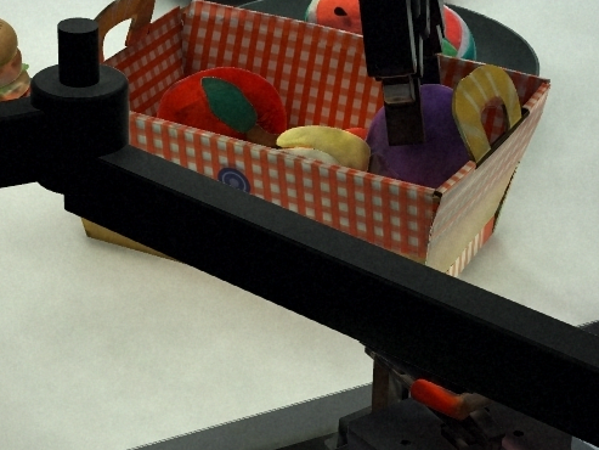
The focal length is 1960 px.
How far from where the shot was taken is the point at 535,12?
5.134ft

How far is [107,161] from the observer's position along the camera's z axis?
0.67 m

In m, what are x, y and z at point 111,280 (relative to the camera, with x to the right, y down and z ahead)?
(-0.112, 0.033, 1.164)

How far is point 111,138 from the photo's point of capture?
672 millimetres

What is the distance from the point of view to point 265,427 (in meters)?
1.05

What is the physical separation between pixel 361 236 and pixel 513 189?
0.22 metres

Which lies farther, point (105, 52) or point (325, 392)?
point (105, 52)

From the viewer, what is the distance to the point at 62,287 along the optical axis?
1155 mm

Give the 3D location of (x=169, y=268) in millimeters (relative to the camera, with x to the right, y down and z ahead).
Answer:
(-78, 26, 1179)

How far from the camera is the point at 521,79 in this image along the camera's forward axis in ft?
3.93

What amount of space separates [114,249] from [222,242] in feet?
1.84

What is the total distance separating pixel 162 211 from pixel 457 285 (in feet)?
0.37

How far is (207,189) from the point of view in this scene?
65.3 cm

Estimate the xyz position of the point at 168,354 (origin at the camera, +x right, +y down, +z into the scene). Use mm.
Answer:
(-73, 72, 1092)

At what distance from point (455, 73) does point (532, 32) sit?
1.070 ft

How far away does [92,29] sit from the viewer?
66.2 centimetres

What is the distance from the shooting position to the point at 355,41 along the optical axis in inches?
49.00

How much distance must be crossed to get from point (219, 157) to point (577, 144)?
1.103ft

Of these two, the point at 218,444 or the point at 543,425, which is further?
the point at 218,444

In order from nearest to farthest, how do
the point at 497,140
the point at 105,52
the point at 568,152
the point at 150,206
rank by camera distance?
the point at 150,206 < the point at 497,140 < the point at 568,152 < the point at 105,52

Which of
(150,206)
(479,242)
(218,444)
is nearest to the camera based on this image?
(150,206)

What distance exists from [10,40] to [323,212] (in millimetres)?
336

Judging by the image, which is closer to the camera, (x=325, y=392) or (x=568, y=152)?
(x=325, y=392)
